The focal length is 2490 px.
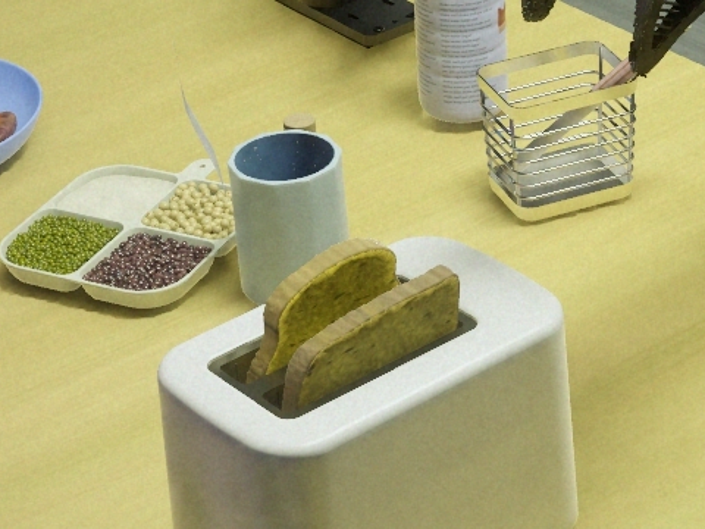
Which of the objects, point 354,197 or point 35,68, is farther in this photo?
point 35,68

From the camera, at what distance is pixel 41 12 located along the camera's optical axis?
2.28 m

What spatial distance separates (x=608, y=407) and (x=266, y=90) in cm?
56.1

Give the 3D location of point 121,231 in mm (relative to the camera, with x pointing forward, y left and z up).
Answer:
(1886, 175, 25)

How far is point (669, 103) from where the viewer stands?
203.2 cm

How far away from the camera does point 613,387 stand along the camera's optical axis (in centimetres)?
168.6

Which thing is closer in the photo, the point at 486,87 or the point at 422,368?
the point at 422,368

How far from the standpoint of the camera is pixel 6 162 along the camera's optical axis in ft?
6.67

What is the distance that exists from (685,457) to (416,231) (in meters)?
0.36

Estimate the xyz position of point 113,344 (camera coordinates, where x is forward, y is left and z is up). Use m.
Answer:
(1.782, 0.171, -0.057)

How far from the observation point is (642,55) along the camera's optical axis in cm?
144.3

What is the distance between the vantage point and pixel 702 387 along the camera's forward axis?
1.68 metres

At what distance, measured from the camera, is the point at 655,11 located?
4.675 ft

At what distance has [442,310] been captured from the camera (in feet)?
4.74

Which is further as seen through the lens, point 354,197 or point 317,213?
point 354,197

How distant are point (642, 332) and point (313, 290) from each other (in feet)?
1.27

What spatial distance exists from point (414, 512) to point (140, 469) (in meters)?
0.28
